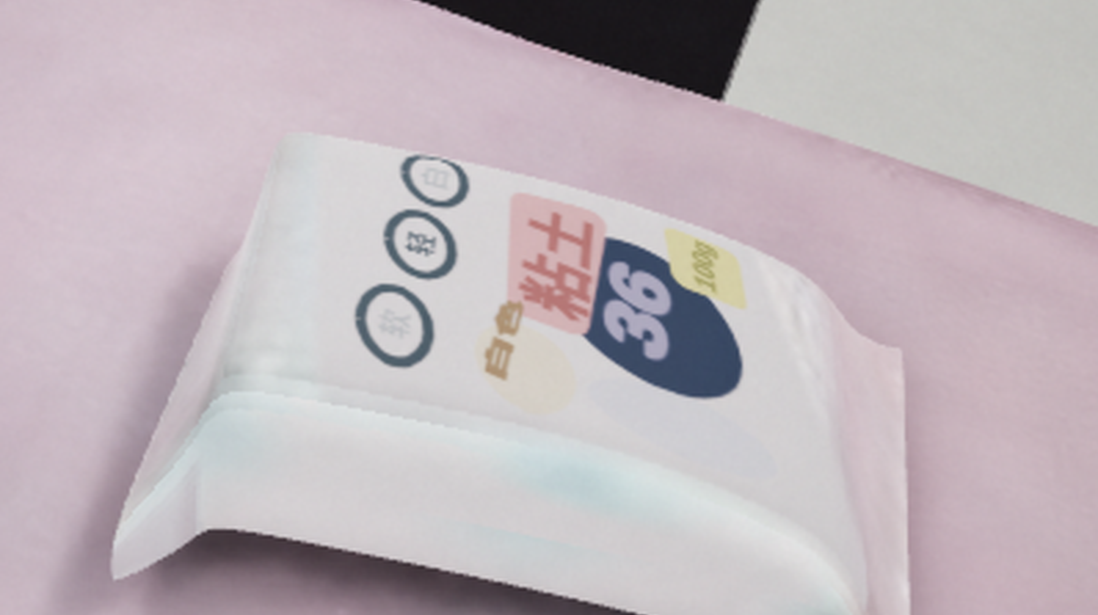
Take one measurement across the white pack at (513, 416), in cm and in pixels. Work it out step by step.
Physical size ≈ 13.3 cm
Endpoints: (190, 349), (907, 499)
Size in pixels = √((907 − 190)² + (499 − 349)²) = 733 px
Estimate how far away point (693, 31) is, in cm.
47.1
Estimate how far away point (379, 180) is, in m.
0.241
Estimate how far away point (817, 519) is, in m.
0.210
